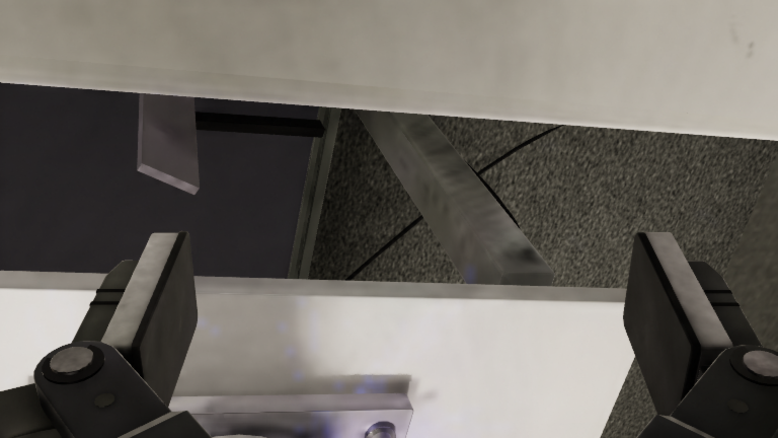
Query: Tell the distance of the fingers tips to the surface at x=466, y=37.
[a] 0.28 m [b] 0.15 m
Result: [b] 0.15 m
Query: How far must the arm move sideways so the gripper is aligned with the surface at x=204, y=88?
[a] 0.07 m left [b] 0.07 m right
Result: [a] 0.07 m left
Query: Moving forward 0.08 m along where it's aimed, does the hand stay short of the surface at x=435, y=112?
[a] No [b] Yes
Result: [b] Yes
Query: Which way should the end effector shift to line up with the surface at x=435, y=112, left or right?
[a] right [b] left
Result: [a] right
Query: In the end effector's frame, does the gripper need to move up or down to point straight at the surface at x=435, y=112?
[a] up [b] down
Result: [b] down
